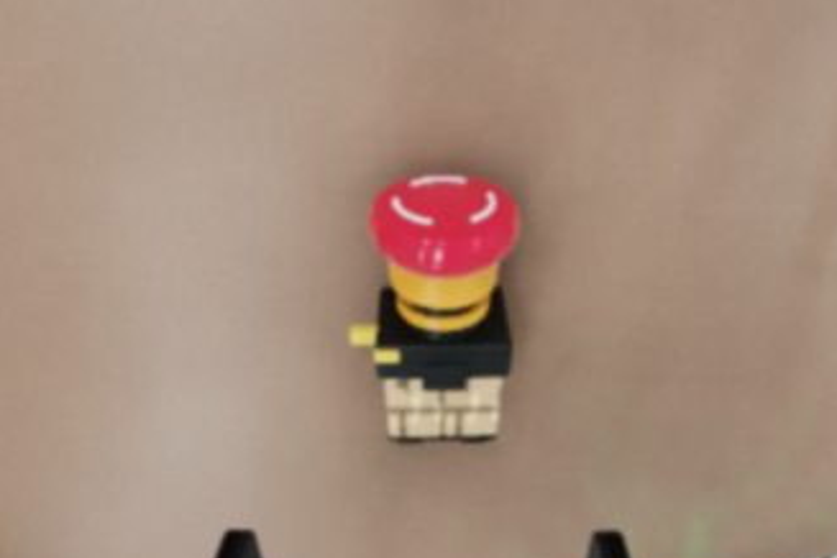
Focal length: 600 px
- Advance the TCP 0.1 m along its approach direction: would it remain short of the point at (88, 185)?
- no
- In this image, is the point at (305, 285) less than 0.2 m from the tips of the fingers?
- yes
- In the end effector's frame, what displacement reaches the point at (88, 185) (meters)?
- Go 0.110 m to the left, 0.069 m up and 0.068 m forward.
